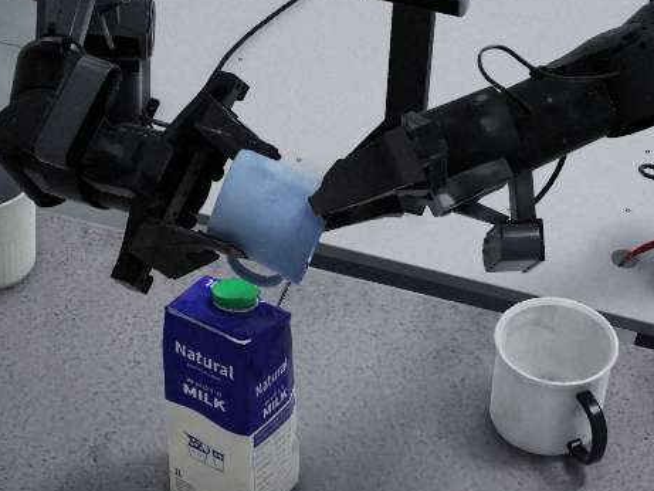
Quick one: depth of the blue cup @ (268, 200)? Answer in a sentence.
I'd say 1.38 m.
the spot at pixel (352, 101) or the spot at pixel (515, 119) nearer to camera
Tell me briefly.
The spot at pixel (515, 119), it seems.
Is it the case that the spot at pixel (285, 256) is closer to the camera than the spot at pixel (328, 430)? Yes or no?
yes
